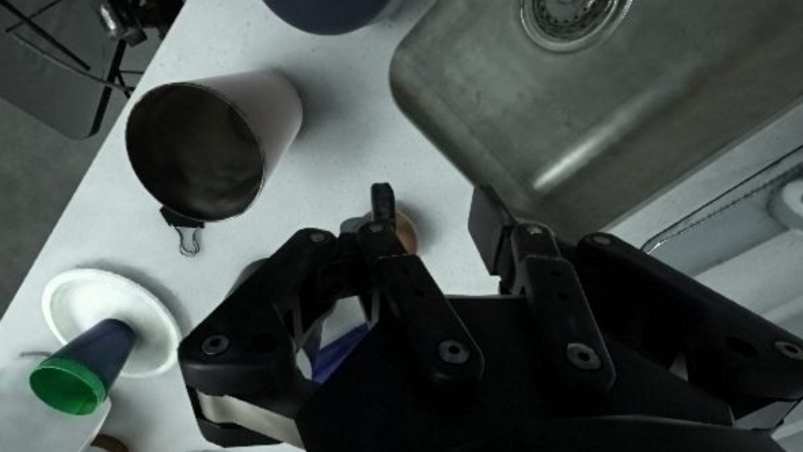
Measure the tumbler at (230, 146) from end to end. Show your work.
Physical size ≈ 12.1 cm
Edges: (130, 162), (295, 136)
Apparent size = √((295 − 130)² + (162 − 136)²) = 167 px
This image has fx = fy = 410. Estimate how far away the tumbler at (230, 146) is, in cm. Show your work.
Distance = focal length × physical size / apparent size = 410 × 12.1 / 167 = 29.7 cm
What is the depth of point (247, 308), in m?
0.094
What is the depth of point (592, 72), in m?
0.468
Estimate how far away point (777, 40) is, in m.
0.409
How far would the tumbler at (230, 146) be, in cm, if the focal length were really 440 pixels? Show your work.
Distance = focal length × physical size / apparent size = 440 × 12.1 / 167 = 31.9 cm
